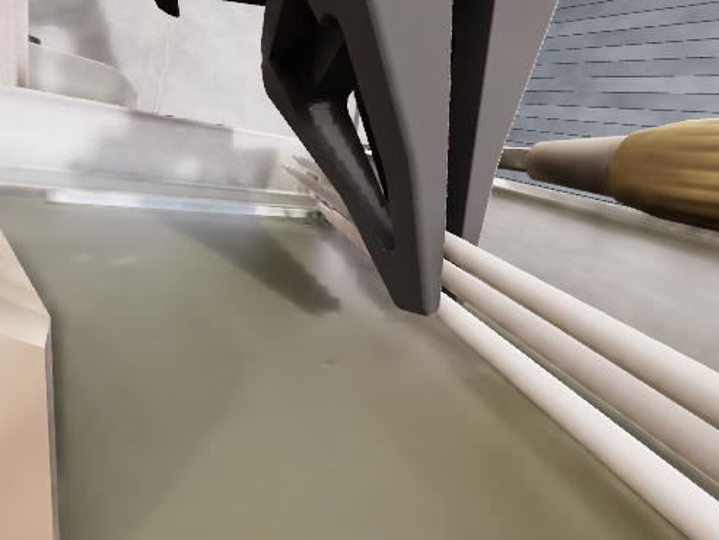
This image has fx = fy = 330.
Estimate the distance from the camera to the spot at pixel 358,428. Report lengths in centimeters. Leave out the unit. 7.3
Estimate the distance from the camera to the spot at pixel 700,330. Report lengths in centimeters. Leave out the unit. 6.5
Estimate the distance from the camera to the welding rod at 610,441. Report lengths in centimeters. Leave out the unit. 4.6
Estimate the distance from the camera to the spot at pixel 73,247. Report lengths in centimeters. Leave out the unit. 12.2
